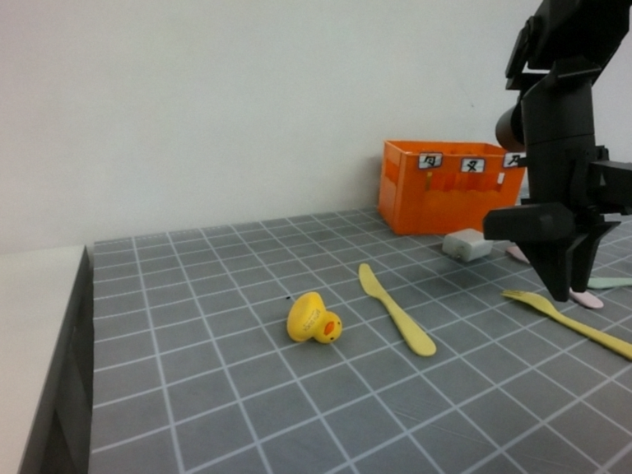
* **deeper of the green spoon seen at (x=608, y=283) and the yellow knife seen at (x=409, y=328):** the green spoon
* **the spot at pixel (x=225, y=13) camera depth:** 49.3 cm
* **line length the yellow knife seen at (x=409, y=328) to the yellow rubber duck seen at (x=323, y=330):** 8.8 cm
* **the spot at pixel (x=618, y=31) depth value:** 30.4 cm
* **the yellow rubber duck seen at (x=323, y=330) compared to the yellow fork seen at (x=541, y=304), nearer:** the yellow rubber duck
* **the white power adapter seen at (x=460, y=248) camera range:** 49.4 cm
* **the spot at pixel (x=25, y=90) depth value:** 43.1 cm
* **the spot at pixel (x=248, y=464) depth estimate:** 22.8 cm
